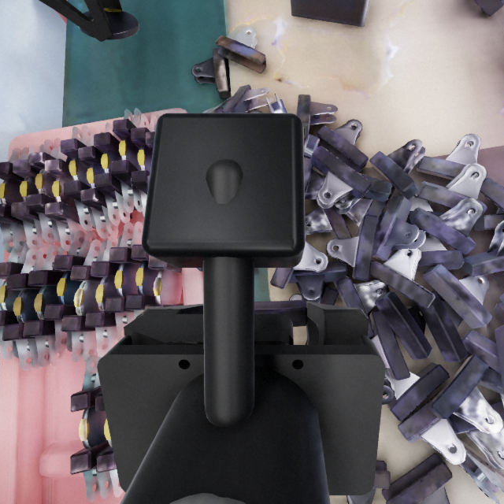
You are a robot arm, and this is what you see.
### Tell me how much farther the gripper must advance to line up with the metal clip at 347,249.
About 6.2 centimetres

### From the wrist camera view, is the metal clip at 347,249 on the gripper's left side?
No

